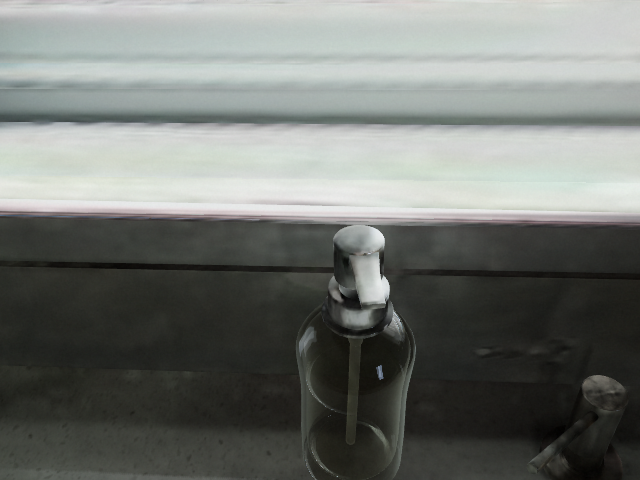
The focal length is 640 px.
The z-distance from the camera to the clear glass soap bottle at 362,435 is 37.3 cm.
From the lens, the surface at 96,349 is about 48.6 cm away.
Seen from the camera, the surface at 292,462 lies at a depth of 43.6 cm.
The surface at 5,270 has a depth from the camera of 43.9 cm.
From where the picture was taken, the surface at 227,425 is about 45.9 cm away.
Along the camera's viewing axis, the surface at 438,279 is 42.8 cm out.
